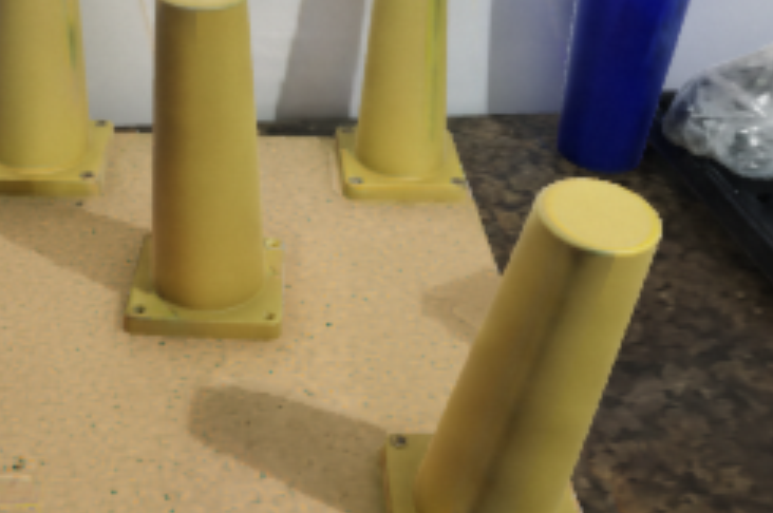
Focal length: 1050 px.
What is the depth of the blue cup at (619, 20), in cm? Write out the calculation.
Actual size: about 5.6 cm
Endpoints: (573, 11), (680, 33)
Size in pixels = sqrt((680 - 573)^2 + (33 - 11)^2) = 109 px
Distance from the camera = focal length * actual size / size in pixels = 1050 * 5.6 / 109 = 53.9 cm
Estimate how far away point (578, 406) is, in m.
0.27
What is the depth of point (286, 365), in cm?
41.1
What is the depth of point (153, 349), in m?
0.41
